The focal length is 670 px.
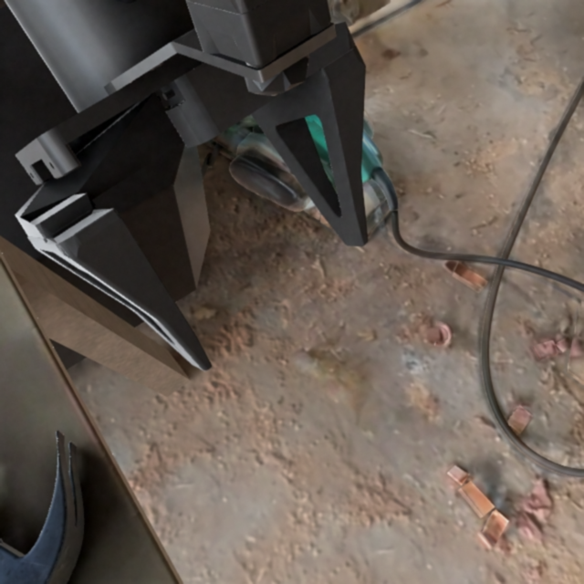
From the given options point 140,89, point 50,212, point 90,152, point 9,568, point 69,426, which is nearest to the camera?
point 140,89

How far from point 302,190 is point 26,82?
0.344 m

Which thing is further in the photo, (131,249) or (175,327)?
(175,327)

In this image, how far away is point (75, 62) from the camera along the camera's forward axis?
217 mm

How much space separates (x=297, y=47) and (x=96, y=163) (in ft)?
0.384

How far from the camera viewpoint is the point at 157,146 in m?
0.260

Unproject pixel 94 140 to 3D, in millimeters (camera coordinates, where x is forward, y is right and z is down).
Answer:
(257, -75, -58)

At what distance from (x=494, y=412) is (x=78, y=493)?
0.582 meters

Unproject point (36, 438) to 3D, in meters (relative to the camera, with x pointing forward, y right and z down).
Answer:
(0.343, -0.130, 0.075)

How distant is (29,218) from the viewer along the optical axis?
241 millimetres

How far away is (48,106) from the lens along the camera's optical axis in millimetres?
683

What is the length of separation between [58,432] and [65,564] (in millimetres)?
58

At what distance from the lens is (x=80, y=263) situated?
0.676 feet

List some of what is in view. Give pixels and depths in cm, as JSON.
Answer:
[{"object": "black power cord", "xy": [503, 422], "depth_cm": 78.3}]

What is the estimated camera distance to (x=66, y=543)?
296 mm

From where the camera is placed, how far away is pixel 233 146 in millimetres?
949

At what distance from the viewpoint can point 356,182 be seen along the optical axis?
0.267m
